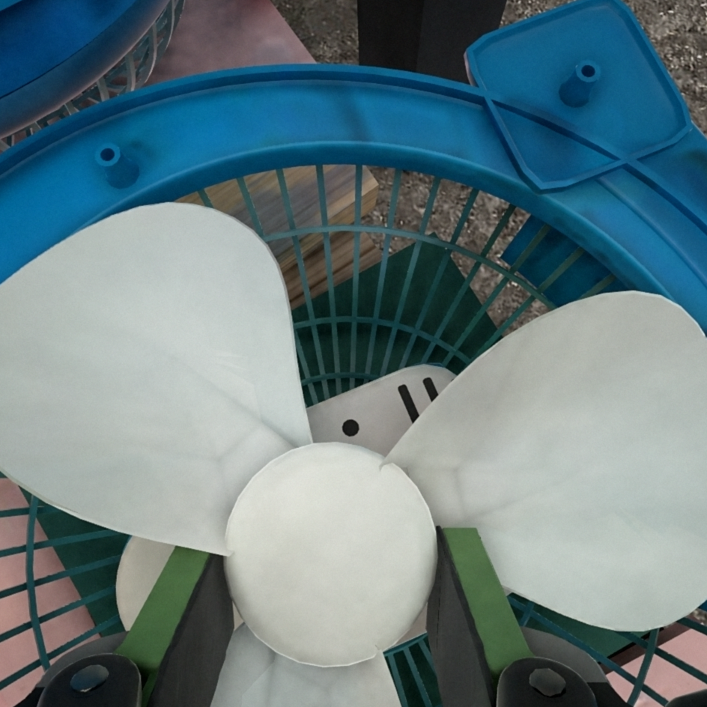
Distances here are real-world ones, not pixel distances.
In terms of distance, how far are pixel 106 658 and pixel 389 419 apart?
0.414ft

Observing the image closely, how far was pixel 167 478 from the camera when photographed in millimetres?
119

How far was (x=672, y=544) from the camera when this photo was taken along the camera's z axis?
0.128 meters

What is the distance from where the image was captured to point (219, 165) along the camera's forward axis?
165 millimetres

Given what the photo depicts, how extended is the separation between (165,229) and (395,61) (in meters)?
0.712

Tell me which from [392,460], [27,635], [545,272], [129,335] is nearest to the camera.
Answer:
[392,460]

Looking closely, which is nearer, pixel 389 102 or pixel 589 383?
pixel 589 383

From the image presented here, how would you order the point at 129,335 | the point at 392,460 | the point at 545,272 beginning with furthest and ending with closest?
the point at 545,272
the point at 129,335
the point at 392,460

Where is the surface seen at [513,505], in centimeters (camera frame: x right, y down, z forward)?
(3.9, 3.7, 13.5)

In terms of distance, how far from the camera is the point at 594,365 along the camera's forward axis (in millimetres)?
122

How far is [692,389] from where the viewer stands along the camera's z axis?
4.90 inches

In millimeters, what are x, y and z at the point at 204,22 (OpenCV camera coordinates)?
(-80, -177, 296)

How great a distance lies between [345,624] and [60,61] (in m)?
0.171

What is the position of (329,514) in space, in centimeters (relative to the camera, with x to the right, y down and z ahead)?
(-0.4, 3.0, 10.4)

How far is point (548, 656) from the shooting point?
0.082m

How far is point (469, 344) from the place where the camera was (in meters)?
0.257

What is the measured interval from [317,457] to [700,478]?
0.293ft

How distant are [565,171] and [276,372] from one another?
0.102 m

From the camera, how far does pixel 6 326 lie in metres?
0.122

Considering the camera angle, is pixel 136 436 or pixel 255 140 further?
pixel 255 140

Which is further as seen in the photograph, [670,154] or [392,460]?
[670,154]

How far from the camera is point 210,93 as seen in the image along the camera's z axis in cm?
16.9
